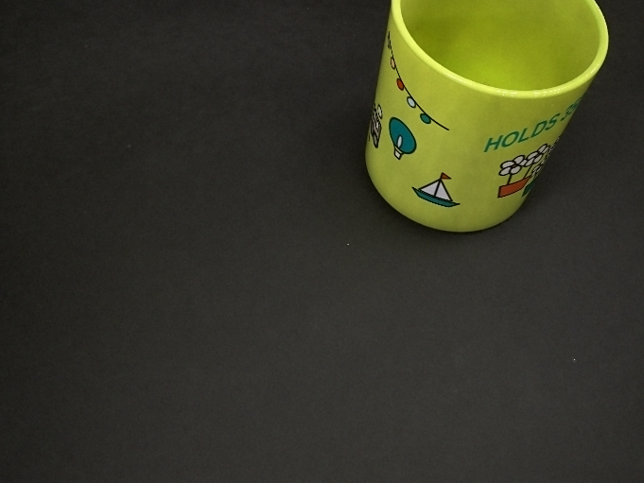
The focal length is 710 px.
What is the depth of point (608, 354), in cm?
30.5
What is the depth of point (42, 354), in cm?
27.5
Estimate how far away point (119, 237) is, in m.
0.31
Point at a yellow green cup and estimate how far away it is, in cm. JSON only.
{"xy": [493, 96], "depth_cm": 25.1}
